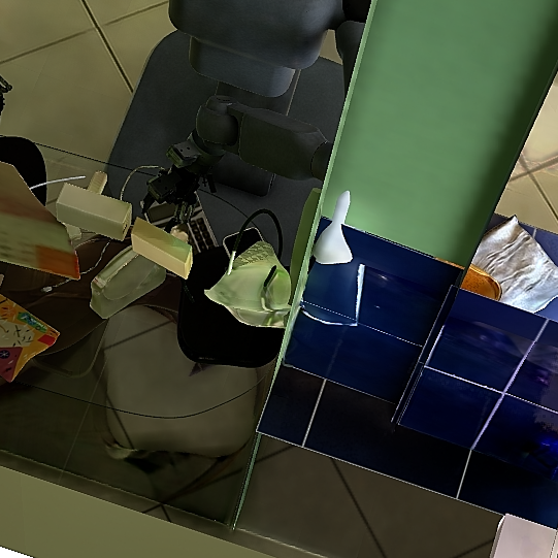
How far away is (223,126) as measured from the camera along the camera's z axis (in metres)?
3.590

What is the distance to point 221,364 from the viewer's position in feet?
13.165

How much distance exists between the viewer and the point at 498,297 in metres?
3.604

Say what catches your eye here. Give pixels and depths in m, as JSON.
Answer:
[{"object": "large flat board", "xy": [13, 221], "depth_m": 3.329}, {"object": "pale yellow block", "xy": [144, 235], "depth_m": 3.156}, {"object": "colourful snack packet", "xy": [14, 328], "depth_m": 4.009}]

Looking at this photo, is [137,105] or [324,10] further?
[137,105]

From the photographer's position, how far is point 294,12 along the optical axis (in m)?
3.508

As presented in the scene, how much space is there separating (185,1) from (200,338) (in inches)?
29.76

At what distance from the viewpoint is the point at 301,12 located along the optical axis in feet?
11.501

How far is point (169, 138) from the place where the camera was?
4.440 metres

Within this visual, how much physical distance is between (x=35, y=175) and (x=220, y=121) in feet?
2.105

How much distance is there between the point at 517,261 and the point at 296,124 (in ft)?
1.787

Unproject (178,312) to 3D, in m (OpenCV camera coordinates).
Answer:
(-0.209, 0.069, 4.001)

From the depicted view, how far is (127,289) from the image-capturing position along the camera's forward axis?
3950 mm

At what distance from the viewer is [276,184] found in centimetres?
441.9

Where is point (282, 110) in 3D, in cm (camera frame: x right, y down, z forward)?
(0.7, -38.0, 432.6)

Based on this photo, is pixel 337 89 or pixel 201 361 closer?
pixel 201 361

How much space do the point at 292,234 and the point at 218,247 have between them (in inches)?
13.67

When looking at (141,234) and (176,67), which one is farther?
(176,67)
